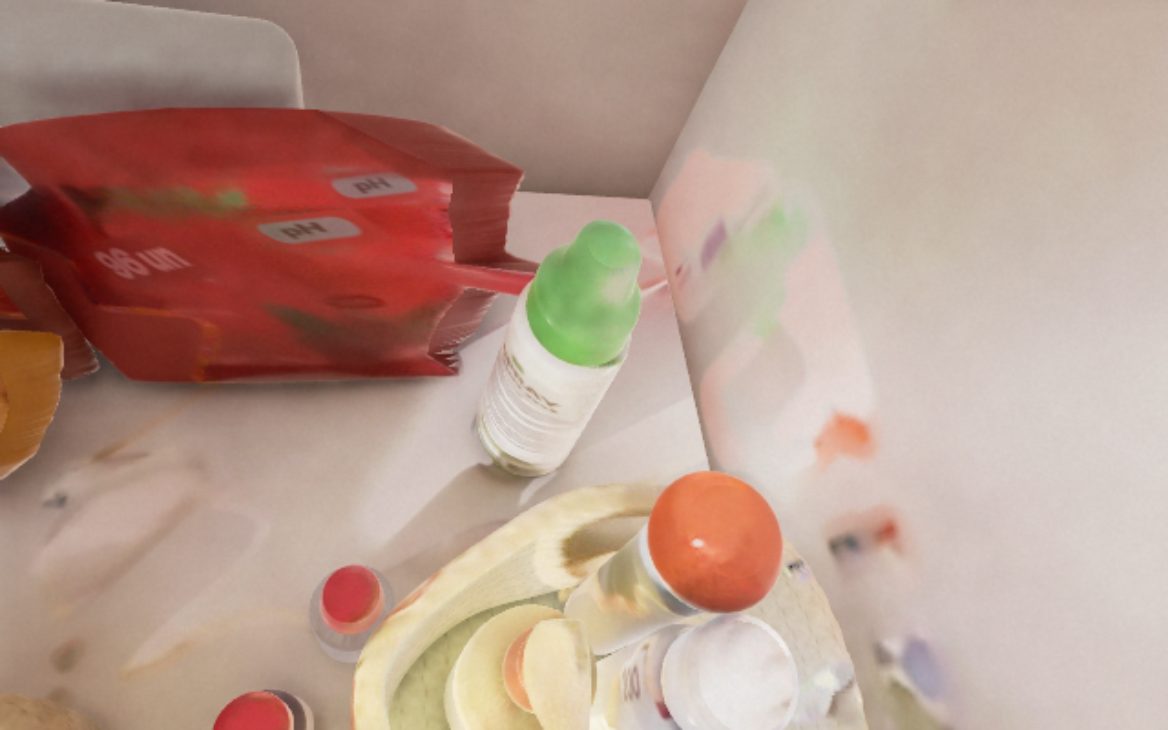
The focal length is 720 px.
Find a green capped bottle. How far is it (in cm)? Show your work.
Location: (515, 411)
Edge pixels: (496, 360), (591, 415)
Size in pixels = √((591 − 496)² + (415 − 360)²) = 110 px
Physical size ≈ 4.9 cm
Distance = focal length × physical size / size in pixels = 720 × 4.9 / 110 = 32.1 cm
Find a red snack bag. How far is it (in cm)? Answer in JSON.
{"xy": [205, 298], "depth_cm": 31.8}
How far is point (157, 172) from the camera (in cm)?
25.8
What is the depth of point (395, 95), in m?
0.40
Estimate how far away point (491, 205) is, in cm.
32.4
